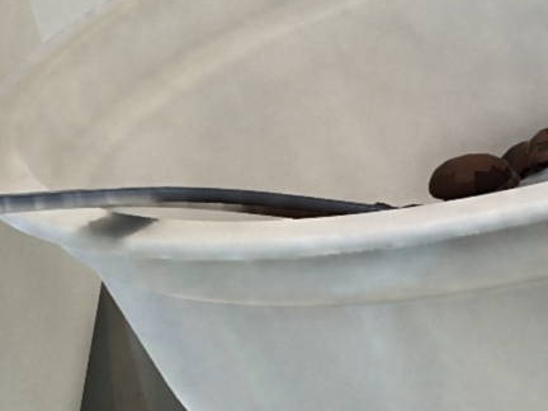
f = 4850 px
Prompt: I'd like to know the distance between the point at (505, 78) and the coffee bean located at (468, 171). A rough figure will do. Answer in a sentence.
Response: I get 3 cm.

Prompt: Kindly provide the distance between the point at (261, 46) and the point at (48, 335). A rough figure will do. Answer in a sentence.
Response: That's roughly 5 cm.

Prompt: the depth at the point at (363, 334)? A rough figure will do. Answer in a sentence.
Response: The point at (363, 334) sits about 57 cm away.

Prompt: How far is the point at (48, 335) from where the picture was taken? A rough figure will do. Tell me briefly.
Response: Roughly 67 cm.

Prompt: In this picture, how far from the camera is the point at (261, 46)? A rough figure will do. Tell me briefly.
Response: About 67 cm from the camera.

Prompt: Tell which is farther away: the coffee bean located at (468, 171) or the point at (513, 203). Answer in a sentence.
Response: The coffee bean located at (468, 171) is more distant.

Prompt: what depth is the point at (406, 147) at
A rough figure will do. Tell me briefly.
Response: Somewhere near 68 cm.

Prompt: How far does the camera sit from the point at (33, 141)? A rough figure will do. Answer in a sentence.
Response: It's roughly 63 cm from the lens.

